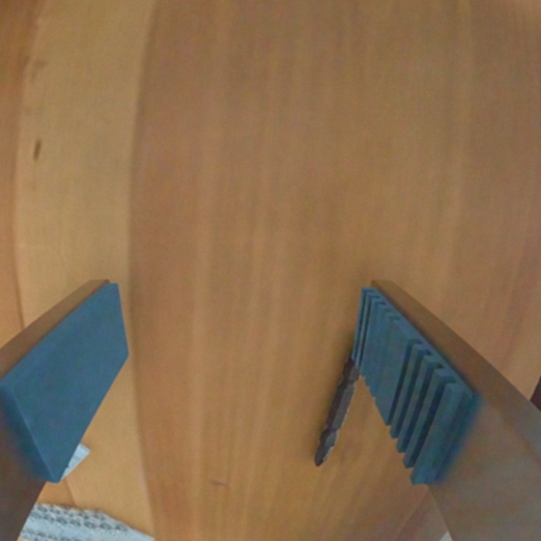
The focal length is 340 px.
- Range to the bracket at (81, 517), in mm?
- I'd say 124 millimeters.
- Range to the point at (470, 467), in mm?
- I'd say 35 millimeters.
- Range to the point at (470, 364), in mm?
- I'd say 43 millimeters.
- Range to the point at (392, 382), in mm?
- I'd say 59 millimeters.
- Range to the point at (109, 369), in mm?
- I'd say 70 millimeters.
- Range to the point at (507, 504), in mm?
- I'd say 26 millimeters.
